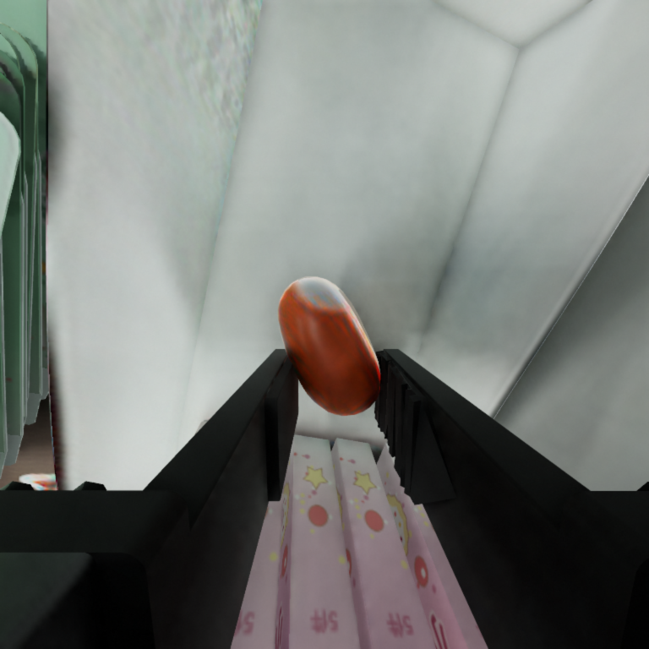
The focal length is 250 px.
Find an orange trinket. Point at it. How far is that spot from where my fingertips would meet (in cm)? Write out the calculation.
Where the fingertips would meet: at (337, 383), depth ≈ 10.5 cm
Orange trinket: at (321, 322), depth ≈ 7.6 cm
Ahead = object depth - fingertip depth = 7.6 - 10.5 = -2.9 cm
Right of the fingertips ≈ -0.6 cm
Down from the fingertips ≈ -2.5 cm
Total distance = √(ahead² + right² + down²) = √((-2.9)² + (-0.6)² + (-2.5)²) = 3.9 cm
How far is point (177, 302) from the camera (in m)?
0.103
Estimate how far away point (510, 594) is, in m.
0.033
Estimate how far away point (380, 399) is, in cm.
9.4
